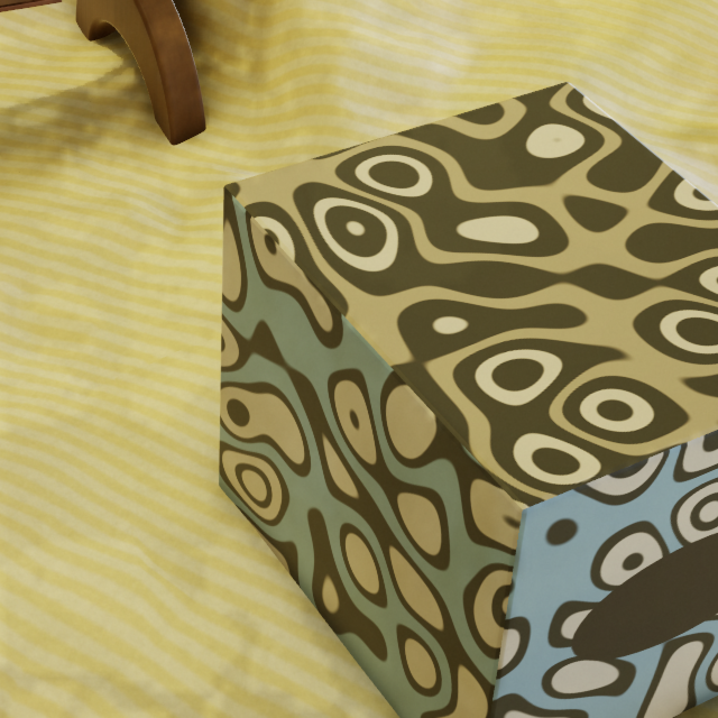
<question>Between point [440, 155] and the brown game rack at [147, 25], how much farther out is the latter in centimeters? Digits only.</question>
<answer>21</answer>
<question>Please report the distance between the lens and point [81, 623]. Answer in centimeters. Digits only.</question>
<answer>53</answer>
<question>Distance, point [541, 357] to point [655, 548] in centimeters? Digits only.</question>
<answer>5</answer>
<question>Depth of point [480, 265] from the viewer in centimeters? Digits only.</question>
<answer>48</answer>
